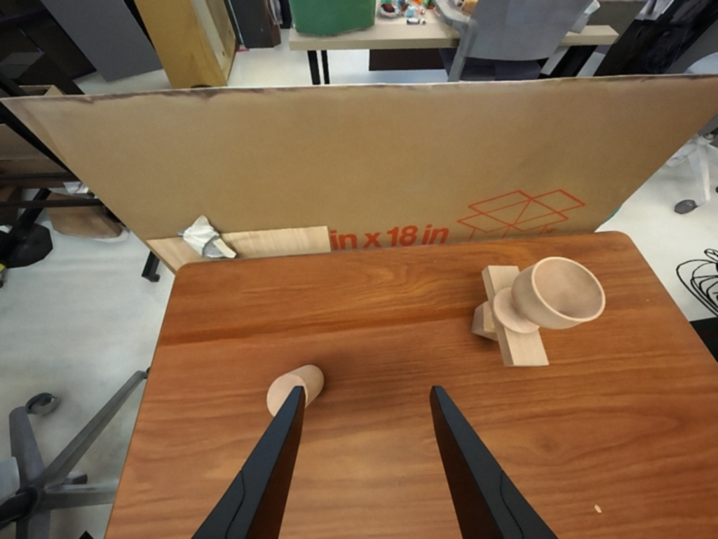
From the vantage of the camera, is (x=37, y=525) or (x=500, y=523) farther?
(x=37, y=525)

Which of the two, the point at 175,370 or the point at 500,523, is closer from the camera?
the point at 500,523

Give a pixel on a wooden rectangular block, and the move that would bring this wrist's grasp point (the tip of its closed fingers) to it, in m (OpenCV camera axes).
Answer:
(519, 348), offset (0.129, 0.008, 0.084)

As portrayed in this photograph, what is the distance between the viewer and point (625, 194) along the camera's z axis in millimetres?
286

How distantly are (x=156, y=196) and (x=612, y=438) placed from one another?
19.76 inches

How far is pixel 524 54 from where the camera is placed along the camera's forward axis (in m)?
0.92

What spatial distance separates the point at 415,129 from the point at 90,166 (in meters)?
0.30

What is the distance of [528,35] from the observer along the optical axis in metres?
0.86

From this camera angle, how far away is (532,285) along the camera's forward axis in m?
0.16

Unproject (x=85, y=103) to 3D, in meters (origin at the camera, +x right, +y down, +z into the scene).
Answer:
(-0.208, -0.126, 0.178)

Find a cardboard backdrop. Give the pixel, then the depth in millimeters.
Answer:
(439, 148), 226 millimeters

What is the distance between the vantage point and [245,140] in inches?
8.17

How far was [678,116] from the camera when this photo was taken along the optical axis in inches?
8.61

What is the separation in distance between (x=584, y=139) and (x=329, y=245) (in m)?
0.29

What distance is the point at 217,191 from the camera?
0.795 feet

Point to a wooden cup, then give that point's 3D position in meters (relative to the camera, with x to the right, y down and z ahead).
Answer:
(554,279), at (0.150, 0.008, 0.179)

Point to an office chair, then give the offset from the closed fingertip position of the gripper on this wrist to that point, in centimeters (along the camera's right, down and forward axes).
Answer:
[47, 497], offset (-85.2, 56.1, 52.5)

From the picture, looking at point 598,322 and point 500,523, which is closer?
point 500,523

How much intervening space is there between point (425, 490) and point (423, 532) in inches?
1.05

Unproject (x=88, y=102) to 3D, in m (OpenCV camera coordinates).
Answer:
(-0.205, -0.127, 0.177)

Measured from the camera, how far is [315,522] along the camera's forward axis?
19.2 cm
